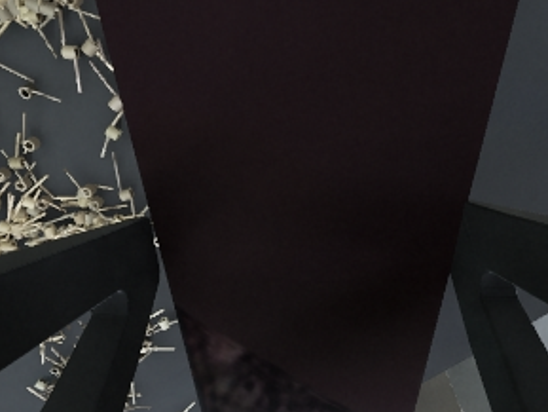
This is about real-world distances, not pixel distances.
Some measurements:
Calculate the distance from pixel (x=116, y=407) to pixel (x=378, y=65).
0.067m

Report the point-to-point distance between pixel (x=226, y=390) and pixel (x=10, y=158).
0.114m

Tell me how far into the scene pixel (x=10, y=158) sits, measured from the camera.
0.151m

Camera distance of pixel (x=116, y=407)?
0.068m

So how far away from us is pixel (x=541, y=333) in this picture?
0.692m

Please identify which of pixel (x=50, y=194) and pixel (x=226, y=390) is nearest the camera.
pixel (x=226, y=390)

please estimate depth for pixel (x=378, y=65)
0.061m

So how far away from us is pixel (x=315, y=185) in this picture?
0.071m

